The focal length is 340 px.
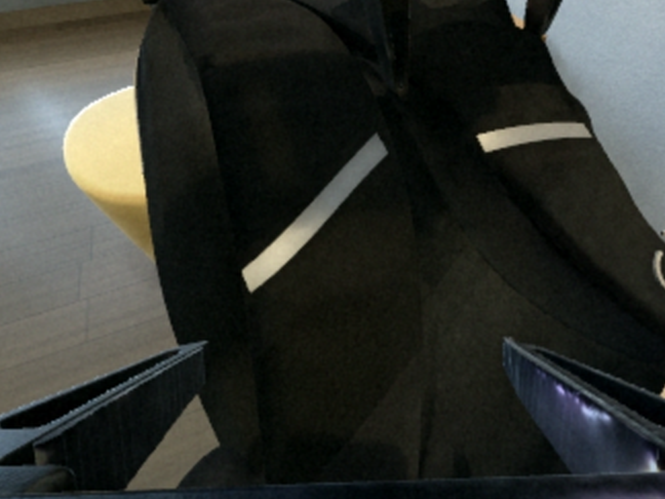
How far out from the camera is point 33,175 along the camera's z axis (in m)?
1.601

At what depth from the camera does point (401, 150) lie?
0.675ft

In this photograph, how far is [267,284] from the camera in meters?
0.127

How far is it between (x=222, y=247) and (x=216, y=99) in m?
0.072

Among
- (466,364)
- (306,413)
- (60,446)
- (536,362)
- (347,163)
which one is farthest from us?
(466,364)

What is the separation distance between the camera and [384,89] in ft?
0.753

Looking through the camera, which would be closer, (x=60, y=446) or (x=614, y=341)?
(x=60, y=446)

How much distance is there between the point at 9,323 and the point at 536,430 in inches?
58.68

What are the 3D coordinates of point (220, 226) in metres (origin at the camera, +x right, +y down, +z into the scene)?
(-0.058, -0.012, 0.192)

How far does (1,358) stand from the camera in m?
1.096

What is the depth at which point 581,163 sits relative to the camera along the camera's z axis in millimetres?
161

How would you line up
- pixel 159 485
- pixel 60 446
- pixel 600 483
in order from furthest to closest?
pixel 159 485 → pixel 60 446 → pixel 600 483

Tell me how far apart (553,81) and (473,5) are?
0.073m

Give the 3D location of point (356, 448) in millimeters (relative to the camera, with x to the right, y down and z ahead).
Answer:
(10, 73, 121)

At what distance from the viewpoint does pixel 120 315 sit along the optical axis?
114.7 centimetres

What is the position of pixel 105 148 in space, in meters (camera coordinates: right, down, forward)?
(-0.545, -0.245, 0.908)

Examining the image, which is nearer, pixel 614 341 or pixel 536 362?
pixel 536 362

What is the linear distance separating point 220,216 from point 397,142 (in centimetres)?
11.3

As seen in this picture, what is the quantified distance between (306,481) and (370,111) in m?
0.160

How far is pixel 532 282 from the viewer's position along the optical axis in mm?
198

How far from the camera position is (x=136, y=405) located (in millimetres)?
74

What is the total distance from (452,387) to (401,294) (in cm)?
7.1

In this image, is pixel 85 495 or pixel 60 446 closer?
pixel 85 495
